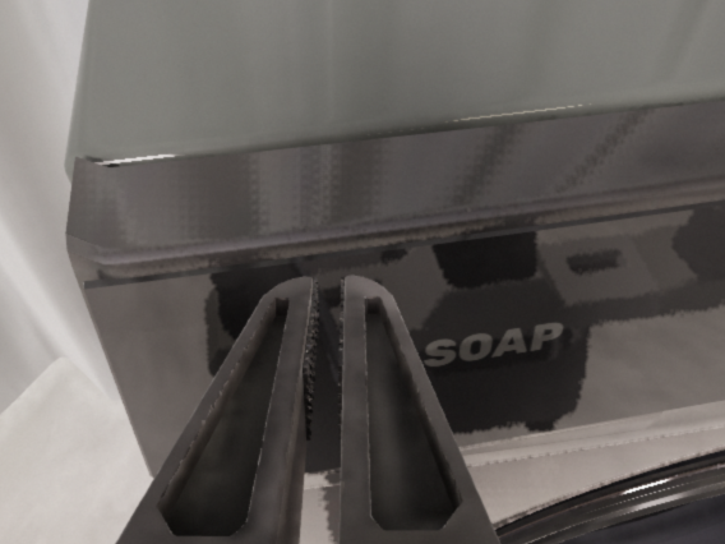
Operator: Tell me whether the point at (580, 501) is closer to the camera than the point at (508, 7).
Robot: No
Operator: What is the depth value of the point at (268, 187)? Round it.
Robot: 0.16 meters
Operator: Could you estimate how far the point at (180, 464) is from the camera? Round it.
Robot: 0.07 meters
